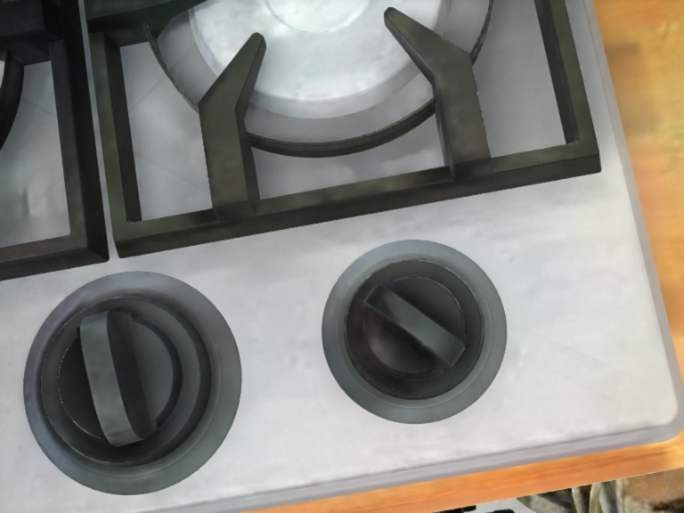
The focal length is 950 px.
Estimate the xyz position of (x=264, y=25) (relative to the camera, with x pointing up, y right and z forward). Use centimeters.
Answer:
(6.7, -2.2, 27.4)

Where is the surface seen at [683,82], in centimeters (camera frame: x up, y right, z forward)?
(5.2, 10.2, 28.5)

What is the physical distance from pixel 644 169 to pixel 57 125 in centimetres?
17.4

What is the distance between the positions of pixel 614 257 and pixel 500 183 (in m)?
0.037

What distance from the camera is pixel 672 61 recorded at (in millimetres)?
287

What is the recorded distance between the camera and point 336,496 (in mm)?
270

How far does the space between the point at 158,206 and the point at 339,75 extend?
0.210ft

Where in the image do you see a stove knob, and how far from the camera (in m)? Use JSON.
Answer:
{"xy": [403, 321], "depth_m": 0.242}

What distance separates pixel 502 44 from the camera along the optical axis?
0.905ft

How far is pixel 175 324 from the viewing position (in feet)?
0.843

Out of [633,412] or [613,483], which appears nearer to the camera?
[633,412]

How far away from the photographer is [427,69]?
0.260m

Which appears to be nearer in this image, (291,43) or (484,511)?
(291,43)

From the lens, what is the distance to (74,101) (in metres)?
0.272

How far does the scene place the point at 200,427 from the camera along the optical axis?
0.848 feet

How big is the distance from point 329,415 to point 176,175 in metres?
0.082

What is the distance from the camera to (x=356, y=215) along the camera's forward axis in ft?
0.882
